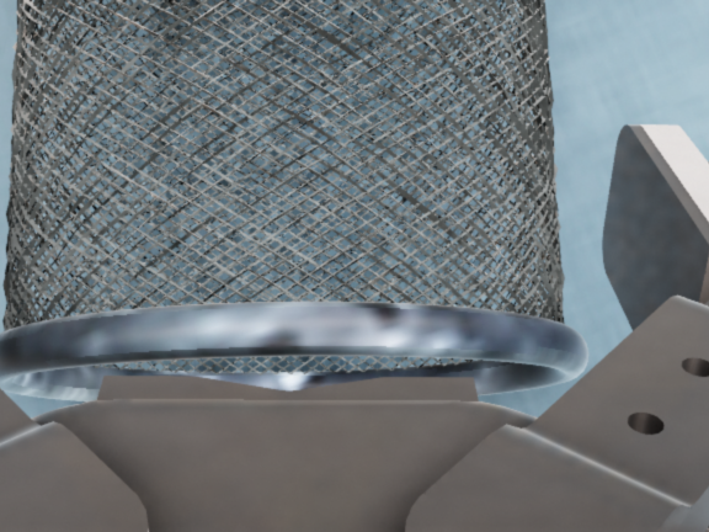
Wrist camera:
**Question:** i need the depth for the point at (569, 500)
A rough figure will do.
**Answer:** 6 cm.

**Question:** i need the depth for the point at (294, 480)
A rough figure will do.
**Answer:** 8 cm.

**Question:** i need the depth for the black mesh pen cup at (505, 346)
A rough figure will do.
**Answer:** 12 cm.

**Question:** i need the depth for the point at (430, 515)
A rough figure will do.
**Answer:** 6 cm.

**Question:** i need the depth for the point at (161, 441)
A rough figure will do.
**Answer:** 8 cm.

